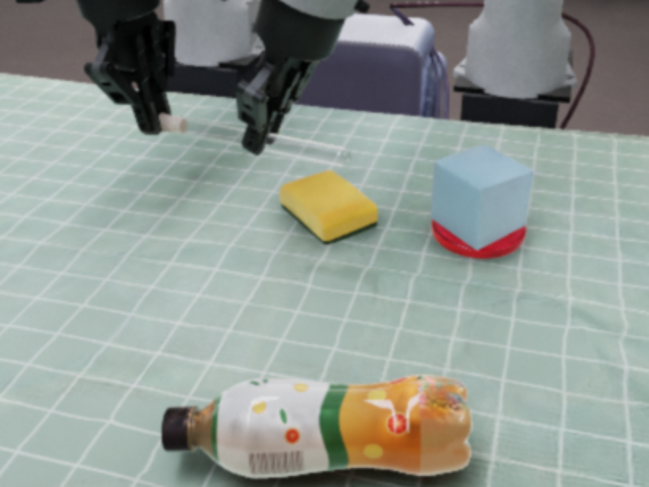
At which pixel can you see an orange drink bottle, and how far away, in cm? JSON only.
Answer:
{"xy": [262, 444], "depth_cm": 46.4}

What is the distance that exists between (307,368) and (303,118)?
1.555ft

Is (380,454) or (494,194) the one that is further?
(494,194)

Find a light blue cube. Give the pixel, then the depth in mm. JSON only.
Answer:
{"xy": [492, 194], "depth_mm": 661}

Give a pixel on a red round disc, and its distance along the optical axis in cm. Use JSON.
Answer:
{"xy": [454, 241], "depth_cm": 70.1}

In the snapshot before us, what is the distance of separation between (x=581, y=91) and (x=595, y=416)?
0.740 m

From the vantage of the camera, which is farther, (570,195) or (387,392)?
(570,195)

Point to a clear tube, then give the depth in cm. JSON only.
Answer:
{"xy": [291, 145], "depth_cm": 70.0}

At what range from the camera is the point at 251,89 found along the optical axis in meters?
0.617

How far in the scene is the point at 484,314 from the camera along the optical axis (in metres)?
0.627

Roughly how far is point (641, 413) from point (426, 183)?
37.5 cm

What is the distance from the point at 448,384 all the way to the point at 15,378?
35.0 cm

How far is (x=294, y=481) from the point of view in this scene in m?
0.498

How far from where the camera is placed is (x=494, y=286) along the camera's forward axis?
0.655 meters

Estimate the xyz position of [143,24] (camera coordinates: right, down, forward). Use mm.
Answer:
(-179, -218, 714)

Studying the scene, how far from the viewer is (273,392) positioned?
1.571 ft

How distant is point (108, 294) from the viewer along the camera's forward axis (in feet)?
2.219

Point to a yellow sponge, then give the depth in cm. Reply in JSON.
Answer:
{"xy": [329, 214], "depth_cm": 71.7}

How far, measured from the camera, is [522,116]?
1.019m

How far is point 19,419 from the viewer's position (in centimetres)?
55.8

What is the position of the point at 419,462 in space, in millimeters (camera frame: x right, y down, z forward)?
(62, 143, 463)
